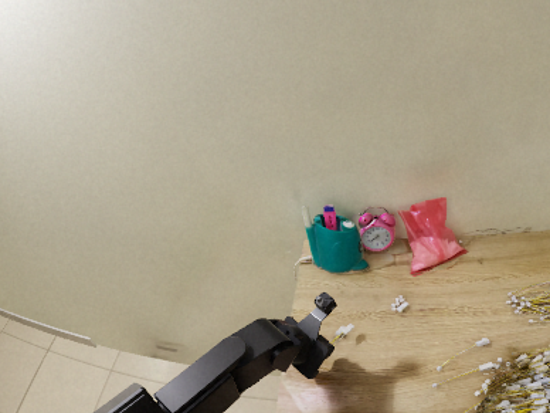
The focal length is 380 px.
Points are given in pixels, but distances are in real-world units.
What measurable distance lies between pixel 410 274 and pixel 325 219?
9.24 inches

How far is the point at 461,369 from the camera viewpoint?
613 millimetres

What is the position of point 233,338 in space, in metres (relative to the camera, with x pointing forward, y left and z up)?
(0.526, 0.066, -0.186)

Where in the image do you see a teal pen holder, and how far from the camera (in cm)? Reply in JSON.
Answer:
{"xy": [336, 259], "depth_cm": 85.8}

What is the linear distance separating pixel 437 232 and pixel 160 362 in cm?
139.1

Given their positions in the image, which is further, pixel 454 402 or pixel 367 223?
pixel 367 223

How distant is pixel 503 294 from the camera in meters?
0.719

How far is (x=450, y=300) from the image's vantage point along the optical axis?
74.9 centimetres

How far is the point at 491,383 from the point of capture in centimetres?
57.0

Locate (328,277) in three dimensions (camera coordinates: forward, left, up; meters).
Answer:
(0.879, -0.119, -0.166)

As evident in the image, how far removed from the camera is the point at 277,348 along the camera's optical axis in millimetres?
530

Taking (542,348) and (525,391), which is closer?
(525,391)

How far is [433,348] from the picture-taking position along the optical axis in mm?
668

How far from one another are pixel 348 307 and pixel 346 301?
0.054ft

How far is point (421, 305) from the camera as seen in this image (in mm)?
756

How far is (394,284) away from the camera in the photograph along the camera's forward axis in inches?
32.31

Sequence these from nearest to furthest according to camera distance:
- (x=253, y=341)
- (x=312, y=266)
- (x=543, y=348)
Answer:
1. (x=253, y=341)
2. (x=543, y=348)
3. (x=312, y=266)

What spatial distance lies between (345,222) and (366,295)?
0.567ft

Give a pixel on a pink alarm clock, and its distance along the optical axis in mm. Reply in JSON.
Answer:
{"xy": [376, 237], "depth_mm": 885}
